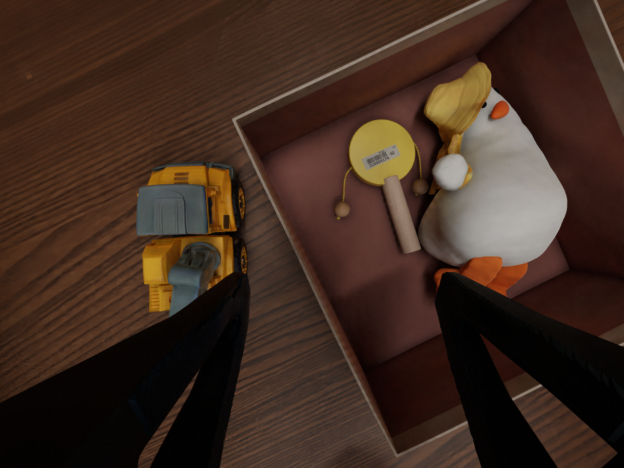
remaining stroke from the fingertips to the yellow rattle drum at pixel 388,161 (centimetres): 15
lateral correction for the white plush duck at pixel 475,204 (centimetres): right: 8
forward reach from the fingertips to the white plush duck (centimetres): 8
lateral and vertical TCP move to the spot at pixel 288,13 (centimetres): left: 3, up: 9
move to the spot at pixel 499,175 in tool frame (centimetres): right: 9, up: 1, forward: 9
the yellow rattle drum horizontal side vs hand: right
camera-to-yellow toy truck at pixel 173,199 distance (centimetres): 18
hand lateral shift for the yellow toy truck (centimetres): left: 9
